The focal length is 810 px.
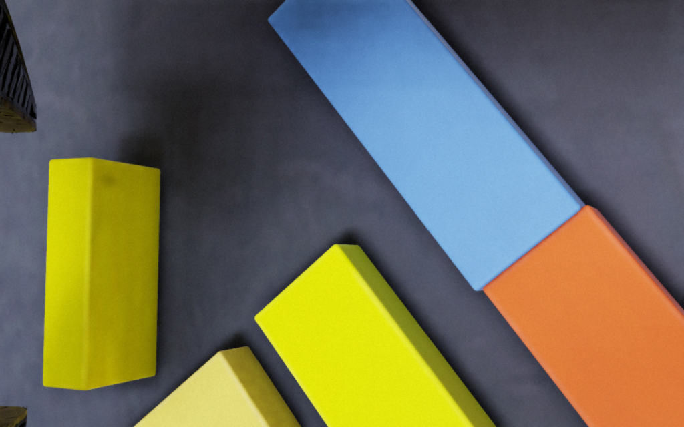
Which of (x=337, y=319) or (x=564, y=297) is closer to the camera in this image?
(x=564, y=297)

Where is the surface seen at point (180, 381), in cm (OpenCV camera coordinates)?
(-4.4, 4.6, 22.0)

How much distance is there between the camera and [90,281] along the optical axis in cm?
19.9

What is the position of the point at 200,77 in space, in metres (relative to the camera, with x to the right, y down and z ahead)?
(-0.039, -0.038, 0.222)

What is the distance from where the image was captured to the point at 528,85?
0.607ft

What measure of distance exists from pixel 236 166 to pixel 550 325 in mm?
94

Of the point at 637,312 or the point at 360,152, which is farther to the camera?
the point at 360,152

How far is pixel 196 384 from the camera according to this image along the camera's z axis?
201 mm

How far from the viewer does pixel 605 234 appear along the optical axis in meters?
0.163

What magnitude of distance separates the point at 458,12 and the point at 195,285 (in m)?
0.099

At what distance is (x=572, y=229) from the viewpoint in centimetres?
16.5

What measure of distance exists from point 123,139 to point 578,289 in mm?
135

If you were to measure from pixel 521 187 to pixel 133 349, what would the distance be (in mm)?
111

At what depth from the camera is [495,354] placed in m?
0.185

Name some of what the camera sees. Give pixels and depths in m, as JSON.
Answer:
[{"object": "blue block", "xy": [458, 191], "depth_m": 0.175}, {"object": "long yellow block", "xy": [383, 349], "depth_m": 0.181}]

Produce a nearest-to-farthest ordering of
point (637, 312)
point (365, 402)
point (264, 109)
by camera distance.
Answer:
point (637, 312) → point (365, 402) → point (264, 109)

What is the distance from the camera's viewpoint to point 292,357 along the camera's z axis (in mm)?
190

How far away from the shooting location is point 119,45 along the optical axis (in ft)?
0.770
